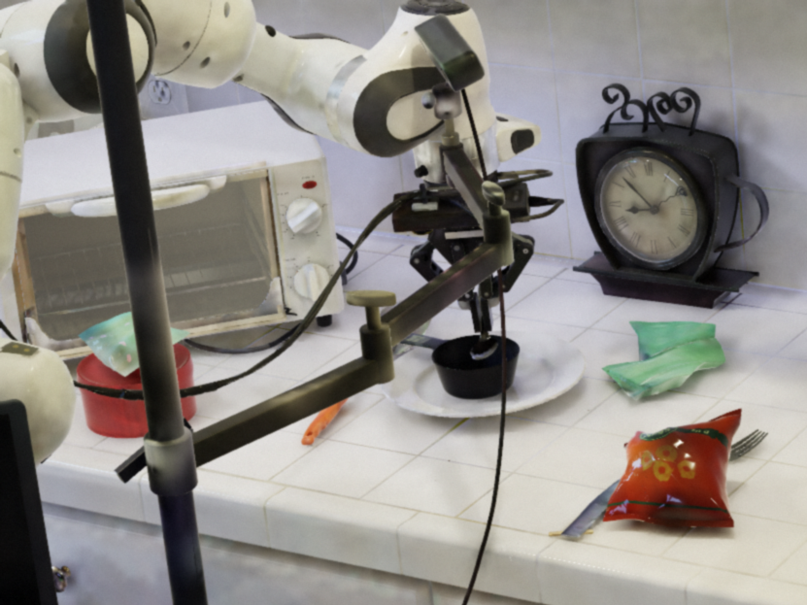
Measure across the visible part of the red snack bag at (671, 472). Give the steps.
Real size ≈ 9.5 cm
Endpoints: (668, 526), (675, 427)
Size in pixels = √((675 − 668)² + (526 − 427)²) = 99 px
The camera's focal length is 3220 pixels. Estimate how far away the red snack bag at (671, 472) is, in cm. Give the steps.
Distance from the camera = focal length × real size / size in pixels = 3220 × 9.5 / 99 = 309.0 cm
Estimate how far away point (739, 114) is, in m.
3.421
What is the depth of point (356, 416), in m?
3.302
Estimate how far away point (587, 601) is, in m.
2.959
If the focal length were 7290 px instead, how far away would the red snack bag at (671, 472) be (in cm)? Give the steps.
Distance from the camera = focal length × real size / size in pixels = 7290 × 9.5 / 99 = 699.5 cm
